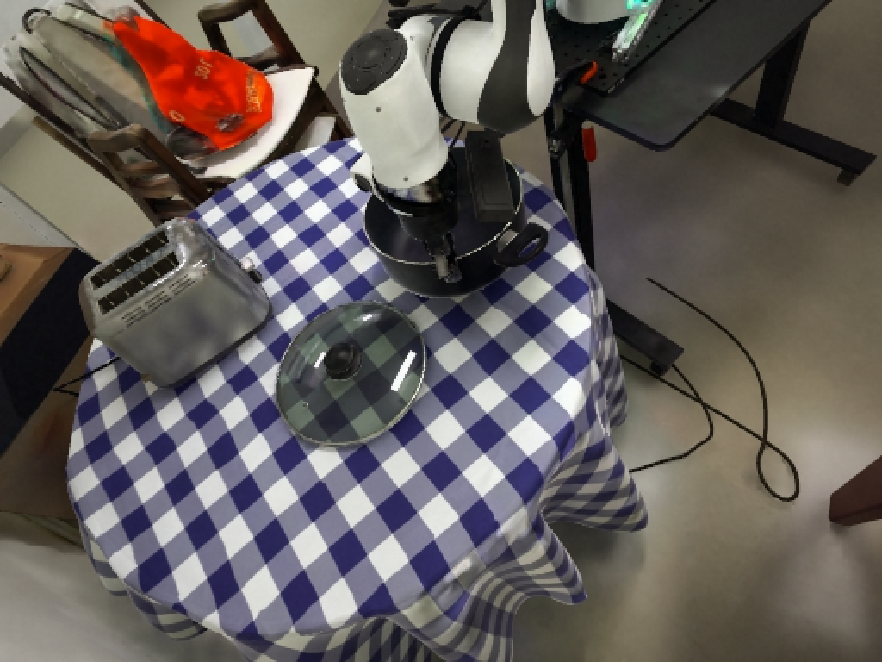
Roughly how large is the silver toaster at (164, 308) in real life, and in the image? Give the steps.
True size ≈ 23.7 cm
Opposite edges: (107, 347), (239, 259)
Size in the image = √((239 − 107)² + (347 − 259)²) = 159 px
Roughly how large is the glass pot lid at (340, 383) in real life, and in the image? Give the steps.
True size ≈ 24.8 cm
Opposite edges: (292, 431), (409, 315)
Size in the image = √((409 − 292)² + (431 − 315)²) = 165 px
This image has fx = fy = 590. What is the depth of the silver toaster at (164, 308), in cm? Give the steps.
Depth = focal length × true size ÷ size in the image = 590 × 23.7 ÷ 159 = 87.9 cm
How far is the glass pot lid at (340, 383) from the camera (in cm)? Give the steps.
Depth = focal length × true size ÷ size in the image = 590 × 24.8 ÷ 165 = 88.7 cm
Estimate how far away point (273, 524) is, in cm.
81.6
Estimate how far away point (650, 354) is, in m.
1.483
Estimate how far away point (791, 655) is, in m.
1.192
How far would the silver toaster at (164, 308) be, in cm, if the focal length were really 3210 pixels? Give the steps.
Depth = focal length × true size ÷ size in the image = 3210 × 23.7 ÷ 159 = 478.5 cm
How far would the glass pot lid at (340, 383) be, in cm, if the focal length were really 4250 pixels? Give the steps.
Depth = focal length × true size ÷ size in the image = 4250 × 24.8 ÷ 165 = 638.8 cm
